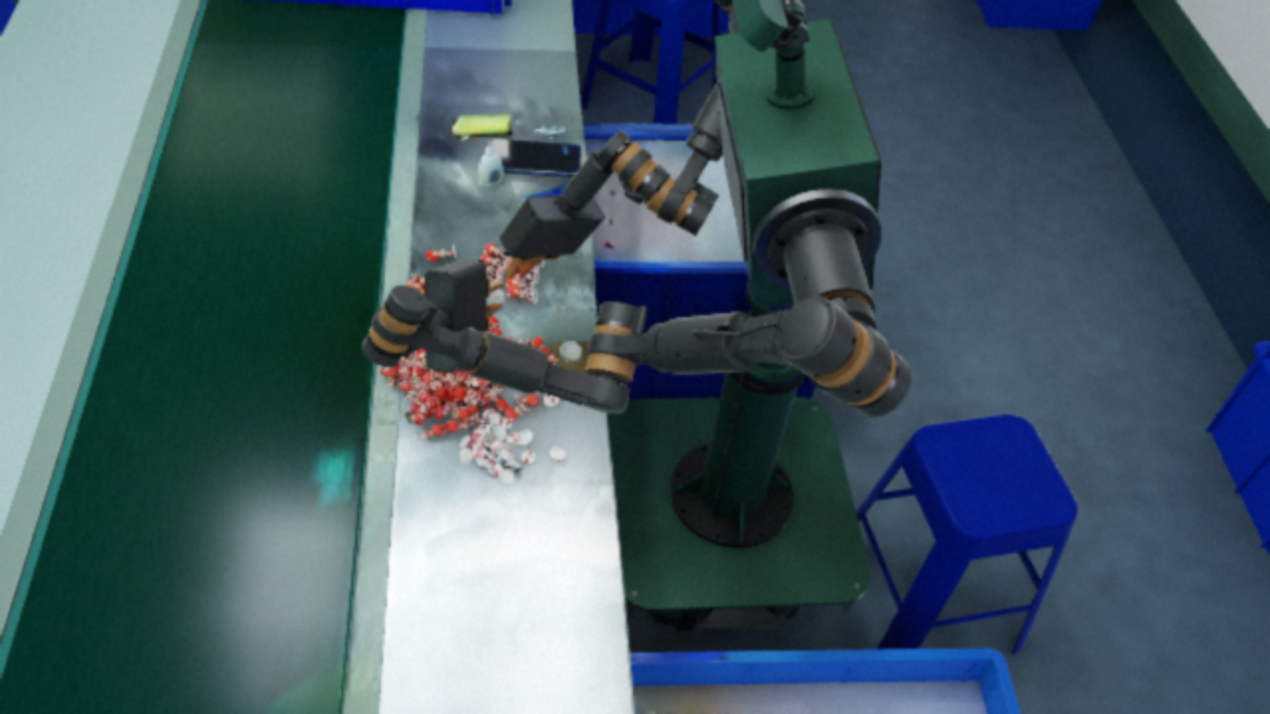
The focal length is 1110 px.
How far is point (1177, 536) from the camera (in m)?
2.58
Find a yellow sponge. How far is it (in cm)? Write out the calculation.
Position in the image: (475, 129)
Endpoints: (452, 124), (511, 124)
Size in pixels = 511 - 452 = 59 px
Actual size ≈ 11.4 cm
Depth = focal length × actual size / size in pixels = 1110 × 11.4 / 59 = 214.5 cm
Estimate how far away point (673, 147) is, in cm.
249.7
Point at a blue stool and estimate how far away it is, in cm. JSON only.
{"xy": [959, 488], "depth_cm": 204.7}
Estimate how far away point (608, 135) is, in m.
2.48
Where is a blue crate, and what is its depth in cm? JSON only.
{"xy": [947, 669], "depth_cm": 169.5}
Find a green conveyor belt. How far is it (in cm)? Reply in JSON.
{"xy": [286, 141], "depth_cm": 208.5}
